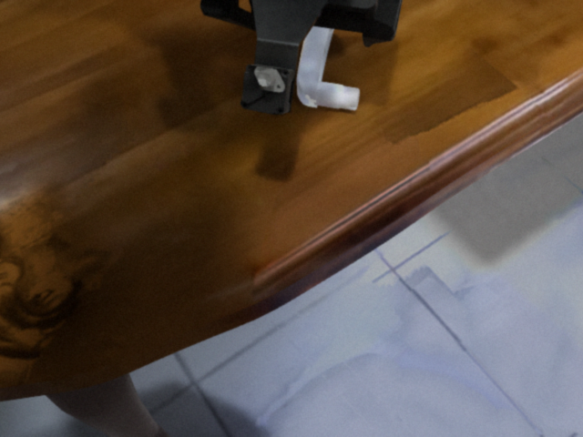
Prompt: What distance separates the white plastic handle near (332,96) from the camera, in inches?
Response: 18.7

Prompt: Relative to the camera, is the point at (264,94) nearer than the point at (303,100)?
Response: Yes

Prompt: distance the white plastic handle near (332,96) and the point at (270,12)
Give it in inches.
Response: 4.0

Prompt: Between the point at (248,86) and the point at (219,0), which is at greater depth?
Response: point at (219,0)

